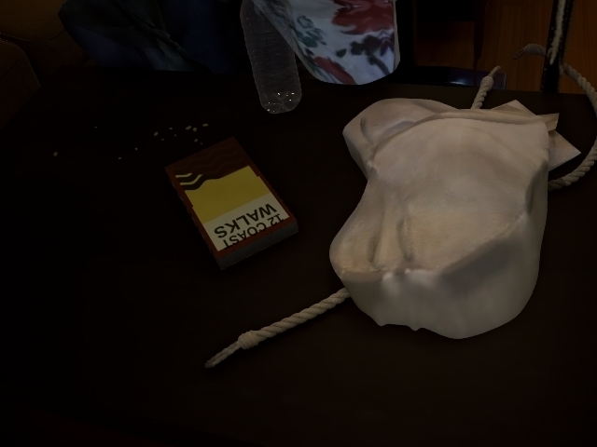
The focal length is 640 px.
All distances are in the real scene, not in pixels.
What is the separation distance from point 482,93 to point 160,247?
0.47 meters

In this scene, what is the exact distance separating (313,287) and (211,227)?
0.14 m

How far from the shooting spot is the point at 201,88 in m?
0.98

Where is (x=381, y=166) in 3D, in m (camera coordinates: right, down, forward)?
(0.097, -0.067, 0.739)

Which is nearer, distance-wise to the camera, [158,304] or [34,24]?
[158,304]

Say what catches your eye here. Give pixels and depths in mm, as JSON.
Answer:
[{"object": "clothes rack", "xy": [550, 73], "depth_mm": 830}, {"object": "white rope", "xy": [565, 180], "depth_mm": 724}, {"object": "twisted rope cord", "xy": [325, 304], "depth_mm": 655}, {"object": "book", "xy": [220, 209], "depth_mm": 758}, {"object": "plastic water bottle", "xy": [284, 87], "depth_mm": 864}]

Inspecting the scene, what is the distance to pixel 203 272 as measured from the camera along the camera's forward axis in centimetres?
72.3

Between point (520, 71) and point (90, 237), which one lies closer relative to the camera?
point (90, 237)

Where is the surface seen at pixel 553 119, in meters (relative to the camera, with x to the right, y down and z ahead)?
(0.315, -0.128, 0.786)

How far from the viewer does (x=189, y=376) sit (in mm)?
633

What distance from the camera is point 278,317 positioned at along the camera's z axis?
66.6 centimetres

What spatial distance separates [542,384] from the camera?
1.879ft

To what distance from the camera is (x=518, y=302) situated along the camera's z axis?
62.4cm

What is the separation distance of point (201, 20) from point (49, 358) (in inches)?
24.75

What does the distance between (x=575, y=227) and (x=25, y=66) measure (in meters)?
0.96

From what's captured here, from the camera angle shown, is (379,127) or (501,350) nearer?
(501,350)

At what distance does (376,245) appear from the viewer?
65.9 centimetres

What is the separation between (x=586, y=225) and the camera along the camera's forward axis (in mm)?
688
